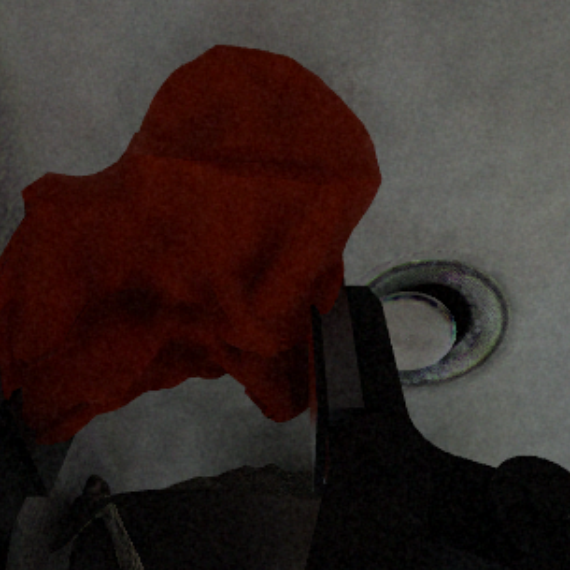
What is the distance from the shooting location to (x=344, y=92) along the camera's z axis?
15.1 cm

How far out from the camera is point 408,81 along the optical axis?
148 mm

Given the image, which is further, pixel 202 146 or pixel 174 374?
pixel 174 374

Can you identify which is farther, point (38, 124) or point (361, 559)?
point (38, 124)

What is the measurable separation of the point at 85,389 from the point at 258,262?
3.3 centimetres

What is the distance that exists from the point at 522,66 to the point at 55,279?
0.465ft

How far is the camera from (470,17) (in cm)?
13.5

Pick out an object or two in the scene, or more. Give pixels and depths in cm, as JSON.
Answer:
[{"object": "red cloth", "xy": [199, 292], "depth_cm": 8.7}]

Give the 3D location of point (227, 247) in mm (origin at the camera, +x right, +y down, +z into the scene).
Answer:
(-9, -6, 76)

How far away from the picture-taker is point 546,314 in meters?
0.204

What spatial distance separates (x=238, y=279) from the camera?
3.17 inches

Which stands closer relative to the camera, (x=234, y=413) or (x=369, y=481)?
(x=369, y=481)

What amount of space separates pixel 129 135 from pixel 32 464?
0.359ft

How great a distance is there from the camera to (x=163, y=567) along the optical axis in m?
0.168

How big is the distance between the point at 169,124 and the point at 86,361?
1.53 inches

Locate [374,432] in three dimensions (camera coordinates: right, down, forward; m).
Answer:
(0.011, 0.018, 0.068)

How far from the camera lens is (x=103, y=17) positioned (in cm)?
13.6

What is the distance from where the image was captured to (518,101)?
0.151 m
